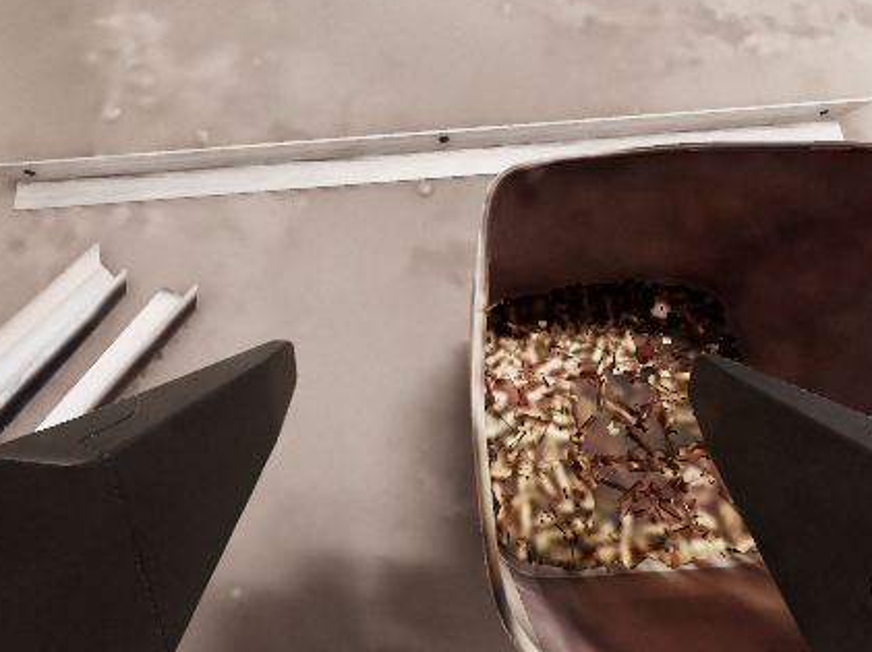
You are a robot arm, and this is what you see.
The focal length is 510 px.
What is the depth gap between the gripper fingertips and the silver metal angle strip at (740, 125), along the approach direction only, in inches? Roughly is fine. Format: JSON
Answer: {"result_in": 9}
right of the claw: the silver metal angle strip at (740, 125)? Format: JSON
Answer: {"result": true}
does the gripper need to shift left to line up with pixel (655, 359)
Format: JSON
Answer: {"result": false}
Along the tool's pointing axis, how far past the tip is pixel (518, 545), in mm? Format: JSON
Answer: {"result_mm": 33}
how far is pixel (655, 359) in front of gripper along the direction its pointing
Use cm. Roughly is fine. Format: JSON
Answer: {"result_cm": 9}
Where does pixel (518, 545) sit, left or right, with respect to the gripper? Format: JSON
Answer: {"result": "right"}
